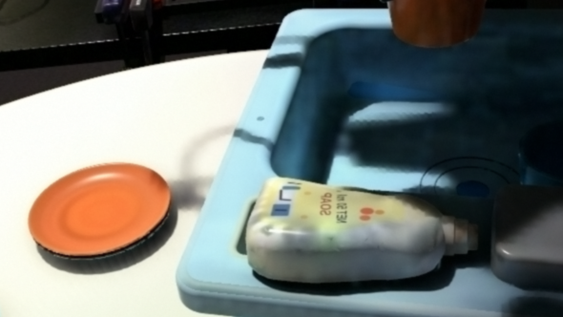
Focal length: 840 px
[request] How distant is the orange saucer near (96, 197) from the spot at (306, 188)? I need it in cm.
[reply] 23.5
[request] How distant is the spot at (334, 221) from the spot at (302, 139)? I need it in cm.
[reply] 16.3
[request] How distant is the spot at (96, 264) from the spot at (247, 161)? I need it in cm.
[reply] 15.3
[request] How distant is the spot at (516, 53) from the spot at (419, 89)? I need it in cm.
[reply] 6.5
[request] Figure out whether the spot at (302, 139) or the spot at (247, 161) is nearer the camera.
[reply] spot at (247, 161)
